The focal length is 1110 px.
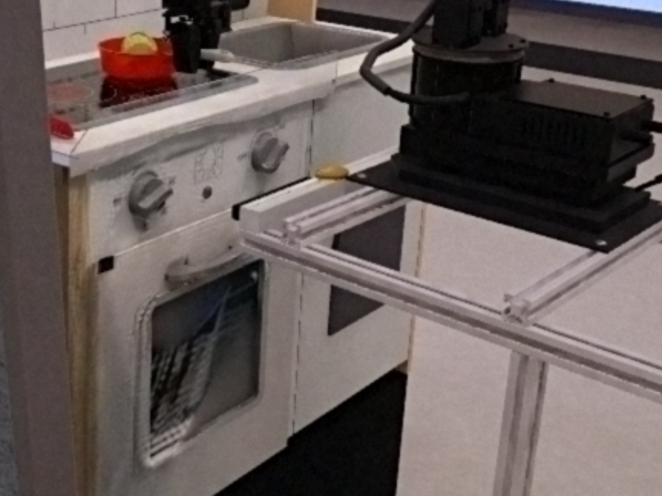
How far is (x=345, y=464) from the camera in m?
1.519

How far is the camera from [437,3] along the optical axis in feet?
3.079

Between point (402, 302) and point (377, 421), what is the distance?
0.744 meters

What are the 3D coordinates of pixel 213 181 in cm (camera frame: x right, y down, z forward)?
(-11.7, -6.6, 110.8)

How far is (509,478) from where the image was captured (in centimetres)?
84.2

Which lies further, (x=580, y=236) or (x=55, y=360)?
(x=580, y=236)

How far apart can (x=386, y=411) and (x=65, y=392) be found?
85.6 cm

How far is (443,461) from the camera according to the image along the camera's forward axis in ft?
5.890

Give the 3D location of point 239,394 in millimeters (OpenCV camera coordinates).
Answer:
(-103, 164, 1254)

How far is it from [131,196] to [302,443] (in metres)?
0.518

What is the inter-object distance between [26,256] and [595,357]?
1.239 feet

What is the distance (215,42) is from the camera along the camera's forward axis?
44.90 inches

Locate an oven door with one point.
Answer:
(149, 397)

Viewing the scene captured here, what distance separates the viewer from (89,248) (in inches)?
38.64

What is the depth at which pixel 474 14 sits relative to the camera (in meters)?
0.940

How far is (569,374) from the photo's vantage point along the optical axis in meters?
2.103
